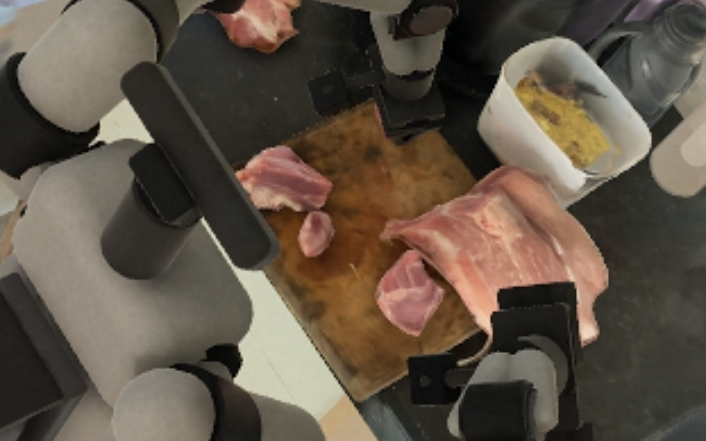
Question: farther from camera: the surface at (x=107, y=401) or the surface at (x=545, y=28)?
Answer: It's the surface at (x=545, y=28).

Question: What's the camera depth reading for the dark grey flask seen at (x=657, y=85) (metres)?
Answer: Roughly 2.15 metres.

Question: Guess how far the bottle seen at (x=704, y=128) is from the lens. [metres]
Answer: It's roughly 2.20 metres from the lens.

